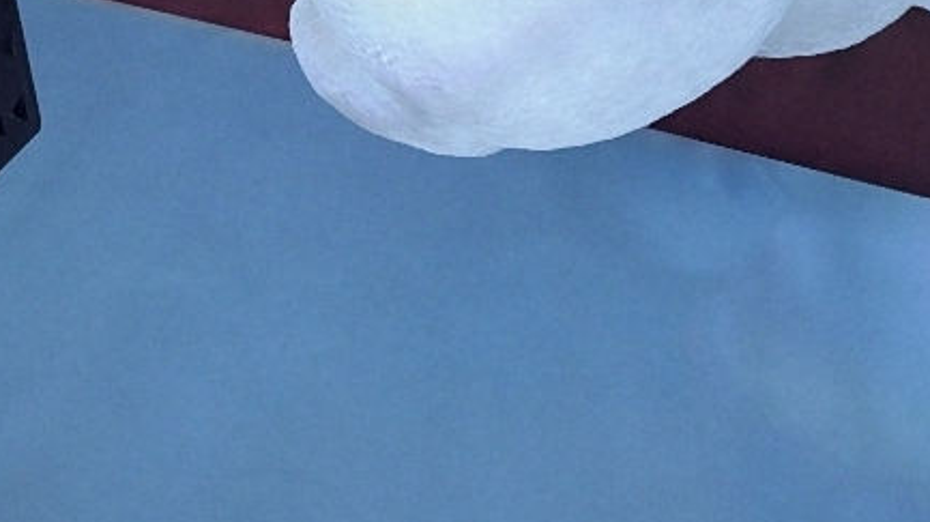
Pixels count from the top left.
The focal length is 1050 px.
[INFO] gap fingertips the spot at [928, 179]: 0.311 meters
